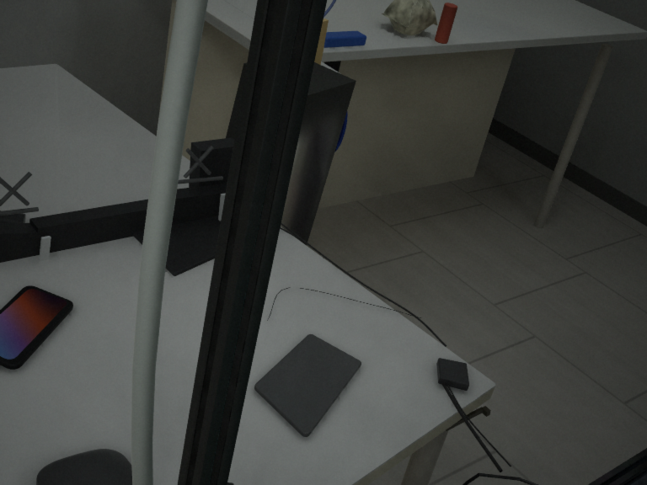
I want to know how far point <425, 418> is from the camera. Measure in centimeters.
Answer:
Close to 108.5 centimetres.
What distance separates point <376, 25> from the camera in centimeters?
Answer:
About 229.3 centimetres.
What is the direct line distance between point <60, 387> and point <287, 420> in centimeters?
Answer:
Roughly 26.7 centimetres.
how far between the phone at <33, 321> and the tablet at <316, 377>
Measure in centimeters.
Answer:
Looks like 36.1 centimetres.
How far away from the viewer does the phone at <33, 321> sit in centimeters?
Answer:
Its depth is about 107.6 centimetres.
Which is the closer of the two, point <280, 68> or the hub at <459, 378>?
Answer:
It's point <280, 68>.
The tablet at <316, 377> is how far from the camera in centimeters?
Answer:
Maybe 109.6 centimetres.
